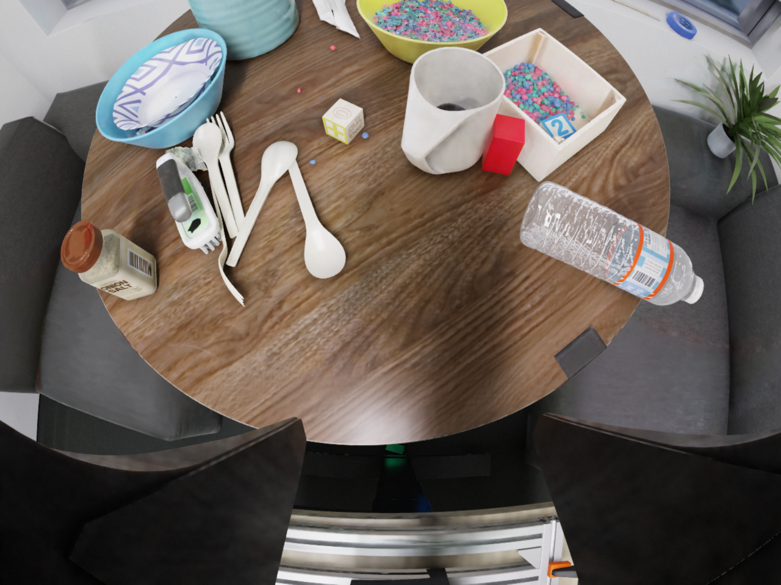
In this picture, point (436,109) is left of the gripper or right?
Right, as far as I can tell.
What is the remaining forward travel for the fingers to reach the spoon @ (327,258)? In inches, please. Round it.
I'd say 10 inches.
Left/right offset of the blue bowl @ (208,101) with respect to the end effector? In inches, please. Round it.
Roughly 8 inches to the left.
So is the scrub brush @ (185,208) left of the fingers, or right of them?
left
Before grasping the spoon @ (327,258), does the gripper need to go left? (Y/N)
Y
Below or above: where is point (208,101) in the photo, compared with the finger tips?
Point (208,101) appears above the finger tips in the photo.
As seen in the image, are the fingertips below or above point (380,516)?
The fingertips appear above point (380,516) in the image.
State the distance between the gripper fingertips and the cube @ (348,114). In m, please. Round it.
0.34 meters.
